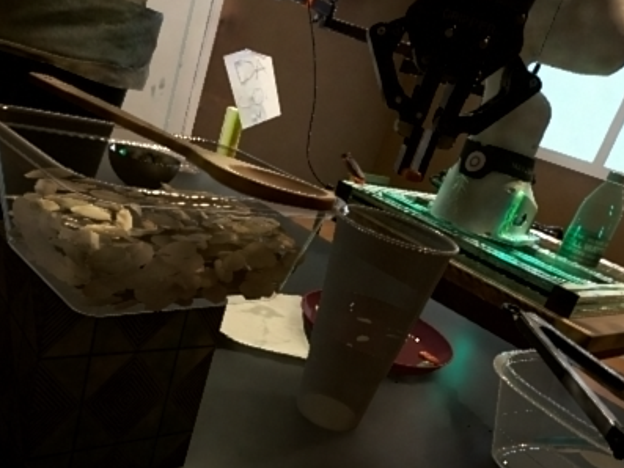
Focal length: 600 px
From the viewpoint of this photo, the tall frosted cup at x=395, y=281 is 43.4 cm away.
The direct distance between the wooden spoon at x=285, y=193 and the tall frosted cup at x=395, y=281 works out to 18.6 cm.
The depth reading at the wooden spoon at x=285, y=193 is 27.1 cm.
